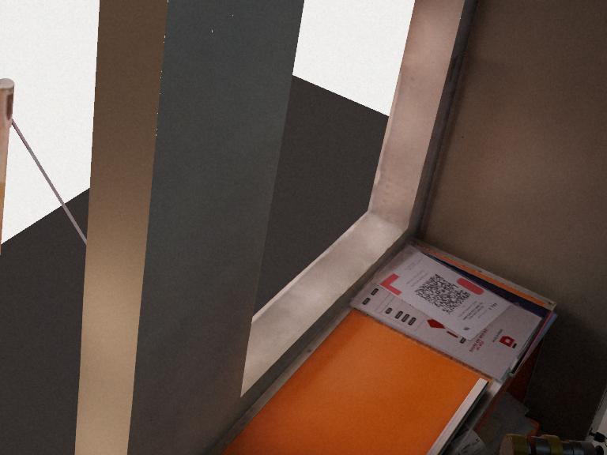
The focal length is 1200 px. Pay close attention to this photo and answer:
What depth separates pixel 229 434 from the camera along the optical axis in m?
1.826

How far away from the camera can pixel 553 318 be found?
2183 mm

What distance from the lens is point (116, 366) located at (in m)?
1.483

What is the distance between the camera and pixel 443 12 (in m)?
2.035

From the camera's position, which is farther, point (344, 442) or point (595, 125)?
point (595, 125)

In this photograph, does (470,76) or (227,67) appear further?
(470,76)

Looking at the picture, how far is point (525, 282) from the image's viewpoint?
7.406 feet

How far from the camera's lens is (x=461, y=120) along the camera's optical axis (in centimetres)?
216.1

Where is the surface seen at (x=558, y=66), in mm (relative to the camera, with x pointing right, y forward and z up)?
(430, 2022, 271)

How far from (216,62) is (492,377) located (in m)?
0.922

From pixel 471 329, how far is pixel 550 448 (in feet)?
2.365

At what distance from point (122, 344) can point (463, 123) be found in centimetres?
92.9

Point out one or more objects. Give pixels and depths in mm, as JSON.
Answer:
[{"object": "dark sheet", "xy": [541, 310], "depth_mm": 2193}, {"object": "notice", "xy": [463, 309], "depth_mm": 2154}, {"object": "leaflet", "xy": [495, 360], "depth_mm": 2056}]

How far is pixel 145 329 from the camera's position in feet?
4.745

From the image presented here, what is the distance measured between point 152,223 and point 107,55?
0.201 meters

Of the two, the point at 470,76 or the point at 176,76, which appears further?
the point at 470,76

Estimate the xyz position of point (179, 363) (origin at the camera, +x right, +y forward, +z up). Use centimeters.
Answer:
(-16.3, 158.3, -18.0)

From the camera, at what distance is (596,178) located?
208.4 centimetres
